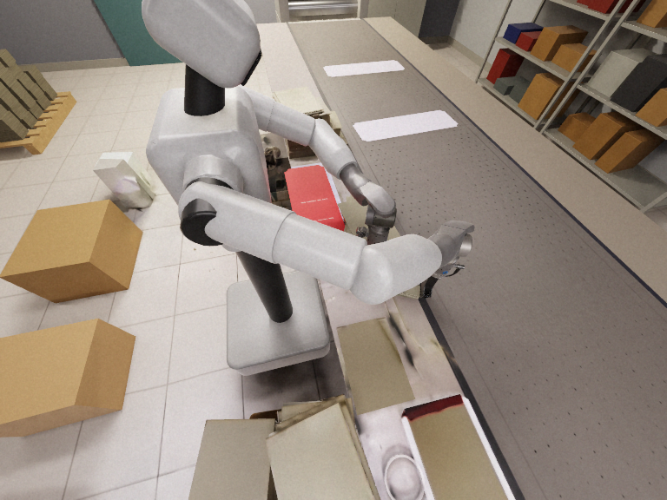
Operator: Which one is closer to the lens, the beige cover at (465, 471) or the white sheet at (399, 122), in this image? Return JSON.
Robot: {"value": "beige cover"}
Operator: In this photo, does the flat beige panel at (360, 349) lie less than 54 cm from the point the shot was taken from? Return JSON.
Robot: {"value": false}
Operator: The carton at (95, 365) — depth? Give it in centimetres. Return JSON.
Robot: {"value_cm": 121.9}
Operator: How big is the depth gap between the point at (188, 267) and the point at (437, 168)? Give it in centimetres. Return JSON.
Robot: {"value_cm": 60.3}
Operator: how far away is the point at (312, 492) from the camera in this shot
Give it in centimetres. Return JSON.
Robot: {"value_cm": 46.1}
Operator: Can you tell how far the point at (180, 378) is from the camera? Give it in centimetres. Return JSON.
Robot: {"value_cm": 141.6}
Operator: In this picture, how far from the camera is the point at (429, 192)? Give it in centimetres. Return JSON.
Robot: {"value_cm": 112.6}
